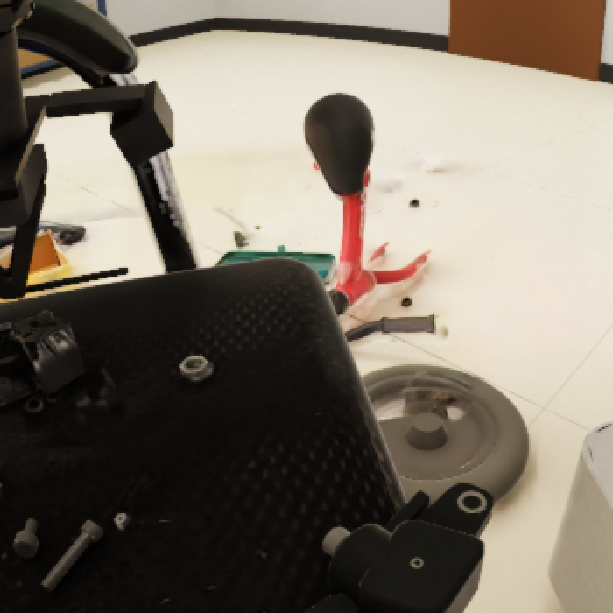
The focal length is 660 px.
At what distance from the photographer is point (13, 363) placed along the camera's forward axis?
31.5cm

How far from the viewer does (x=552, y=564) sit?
0.62 metres

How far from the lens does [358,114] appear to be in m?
1.13

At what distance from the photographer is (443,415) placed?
0.91 m

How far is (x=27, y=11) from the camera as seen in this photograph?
0.851 ft

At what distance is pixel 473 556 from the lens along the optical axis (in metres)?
0.19

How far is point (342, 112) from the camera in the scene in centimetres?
112.0
